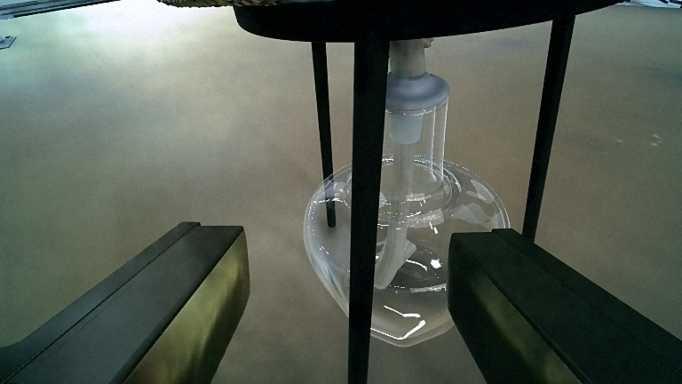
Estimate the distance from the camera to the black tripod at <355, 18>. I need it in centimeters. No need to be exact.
About 4cm.
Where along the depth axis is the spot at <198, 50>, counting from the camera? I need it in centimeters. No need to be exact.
About 58cm.
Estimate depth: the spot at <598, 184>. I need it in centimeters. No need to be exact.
About 20cm.
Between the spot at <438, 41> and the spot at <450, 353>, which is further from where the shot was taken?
The spot at <438, 41>.
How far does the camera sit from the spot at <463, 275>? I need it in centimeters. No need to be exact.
About 6cm.
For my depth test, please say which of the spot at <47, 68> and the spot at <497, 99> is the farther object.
The spot at <47, 68>.
